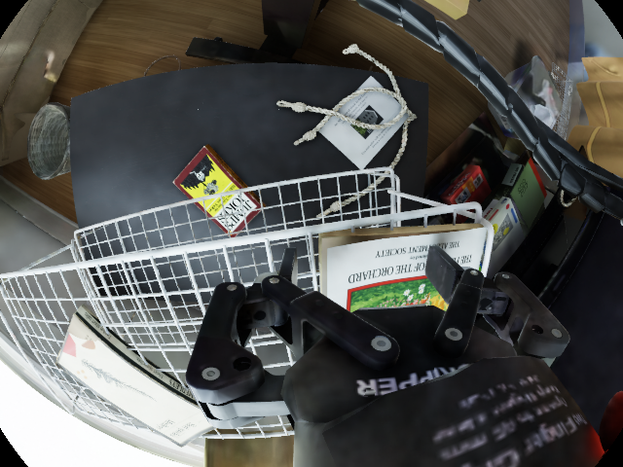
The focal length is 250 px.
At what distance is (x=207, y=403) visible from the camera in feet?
0.193

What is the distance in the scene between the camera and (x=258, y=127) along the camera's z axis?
1.558 ft

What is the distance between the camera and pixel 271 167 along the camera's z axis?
50.4cm

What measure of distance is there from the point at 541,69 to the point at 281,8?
1.319m

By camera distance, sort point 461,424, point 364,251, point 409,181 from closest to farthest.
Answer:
point 461,424, point 364,251, point 409,181

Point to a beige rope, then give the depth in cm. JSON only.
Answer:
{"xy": [294, 106], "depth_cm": 45.8}

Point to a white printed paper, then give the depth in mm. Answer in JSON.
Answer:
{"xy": [365, 149], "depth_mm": 515}

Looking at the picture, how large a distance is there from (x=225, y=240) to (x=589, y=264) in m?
0.976

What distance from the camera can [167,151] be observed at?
1.507 ft

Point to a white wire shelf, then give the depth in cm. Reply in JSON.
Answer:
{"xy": [244, 190], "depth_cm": 33.0}

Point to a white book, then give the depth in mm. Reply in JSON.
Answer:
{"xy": [95, 355], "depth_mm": 154}

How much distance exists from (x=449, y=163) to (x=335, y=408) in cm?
121.5

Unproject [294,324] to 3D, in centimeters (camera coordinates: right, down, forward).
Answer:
(-0.7, 3.5, 9.4)

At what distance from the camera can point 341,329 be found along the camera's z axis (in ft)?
0.244

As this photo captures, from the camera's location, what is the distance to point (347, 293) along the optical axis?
0.510 feet

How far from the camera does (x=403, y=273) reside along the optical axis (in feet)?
0.535

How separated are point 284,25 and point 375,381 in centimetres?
87.7

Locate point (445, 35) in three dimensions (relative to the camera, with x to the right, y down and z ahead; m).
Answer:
(0.032, -0.047, 0.041)

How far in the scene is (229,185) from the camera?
19.20 inches

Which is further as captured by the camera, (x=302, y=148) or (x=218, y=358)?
(x=302, y=148)

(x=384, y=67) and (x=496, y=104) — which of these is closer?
(x=496, y=104)
